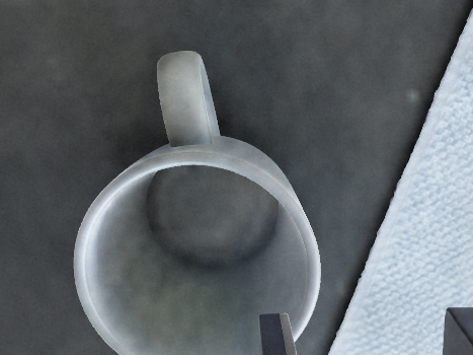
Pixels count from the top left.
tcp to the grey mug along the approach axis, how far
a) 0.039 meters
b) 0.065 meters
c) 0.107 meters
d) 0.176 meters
d) 0.176 meters

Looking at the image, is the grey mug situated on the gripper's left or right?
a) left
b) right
a) left

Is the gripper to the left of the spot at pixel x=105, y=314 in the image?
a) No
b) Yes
a) No

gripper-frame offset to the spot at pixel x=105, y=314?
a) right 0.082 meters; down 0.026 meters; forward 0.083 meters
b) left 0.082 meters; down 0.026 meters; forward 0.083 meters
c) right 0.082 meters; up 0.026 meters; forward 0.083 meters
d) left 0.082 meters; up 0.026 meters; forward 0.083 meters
b) left 0.082 meters; down 0.026 meters; forward 0.083 meters

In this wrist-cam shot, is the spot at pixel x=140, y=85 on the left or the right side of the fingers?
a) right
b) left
b) left

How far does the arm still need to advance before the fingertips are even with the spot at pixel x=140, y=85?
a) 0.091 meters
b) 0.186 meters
b) 0.186 meters

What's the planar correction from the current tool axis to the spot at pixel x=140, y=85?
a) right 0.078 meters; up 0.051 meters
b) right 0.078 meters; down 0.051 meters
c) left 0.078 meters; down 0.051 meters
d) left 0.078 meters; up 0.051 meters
d) left 0.078 meters; up 0.051 meters

